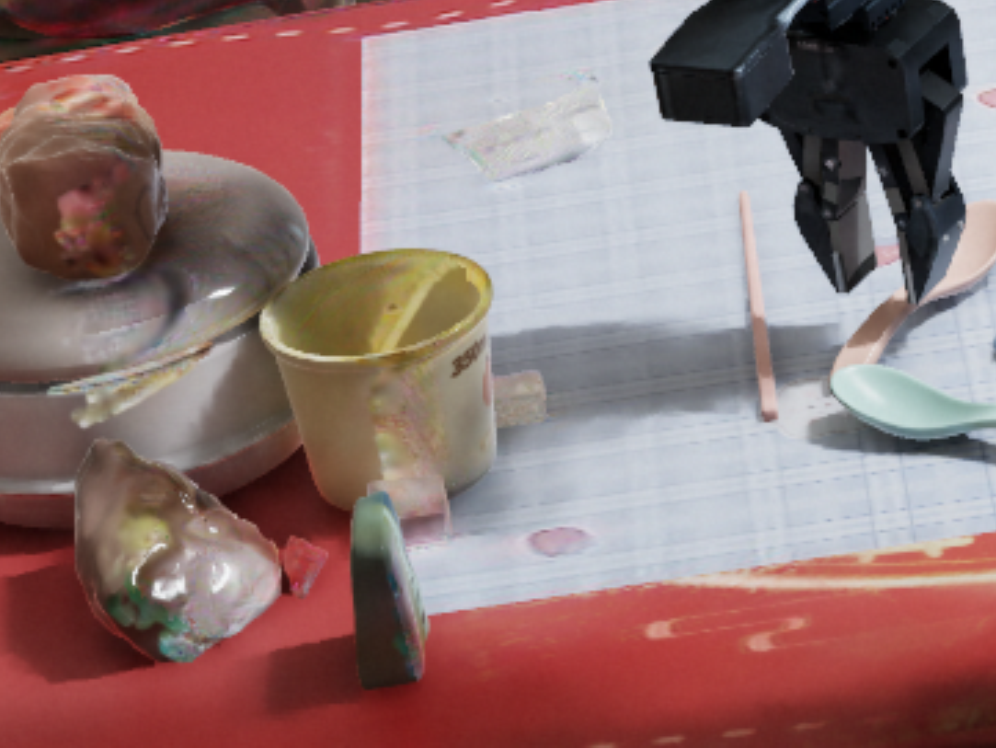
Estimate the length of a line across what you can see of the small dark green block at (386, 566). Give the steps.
True span ≈ 8.1 cm
Endpoints: (381, 491), (395, 687)
Apparent span = √((395 - 381)² + (687 - 491)²) = 196 px
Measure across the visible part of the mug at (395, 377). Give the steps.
True span ≈ 9.0 cm
Endpoints: (287, 392), (490, 364)
Apparent span = √((490 - 287)² + (392 - 364)²) = 205 px
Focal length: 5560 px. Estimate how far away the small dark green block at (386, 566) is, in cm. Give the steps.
Depth = focal length · true span / apparent span = 5560 · 8.1 / 196 = 229.8 cm
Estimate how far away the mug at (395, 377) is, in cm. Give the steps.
Depth = focal length · true span / apparent span = 5560 · 9.0 / 205 = 244.1 cm
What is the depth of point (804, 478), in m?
2.41
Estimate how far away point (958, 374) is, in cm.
247.0
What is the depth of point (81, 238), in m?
2.44
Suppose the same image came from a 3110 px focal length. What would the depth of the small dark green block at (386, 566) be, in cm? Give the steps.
Depth = focal length · true span / apparent span = 3110 · 8.1 / 196 = 128.5 cm
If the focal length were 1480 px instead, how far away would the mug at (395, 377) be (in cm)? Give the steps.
Depth = focal length · true span / apparent span = 1480 · 9.0 / 205 = 65.0 cm
